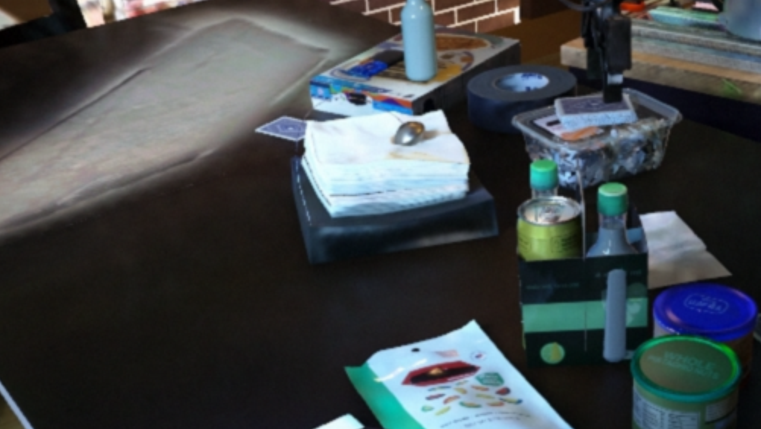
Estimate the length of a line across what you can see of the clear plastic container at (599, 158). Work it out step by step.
Physical size ~ 18.8 cm
Opposite edges: (528, 155), (680, 121)
Size in pixels = sqrt((680 - 528)**2 + (155 - 121)**2) = 156 px
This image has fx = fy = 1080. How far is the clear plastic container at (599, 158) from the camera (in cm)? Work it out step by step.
Distance = focal length * physical size / size in pixels = 1080 * 18.8 / 156 = 130.2 cm
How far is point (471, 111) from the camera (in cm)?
153.5
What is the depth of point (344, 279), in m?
1.170
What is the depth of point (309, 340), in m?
1.066
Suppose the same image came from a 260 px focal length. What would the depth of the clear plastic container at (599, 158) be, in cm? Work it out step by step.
Distance = focal length * physical size / size in pixels = 260 * 18.8 / 156 = 31.3 cm
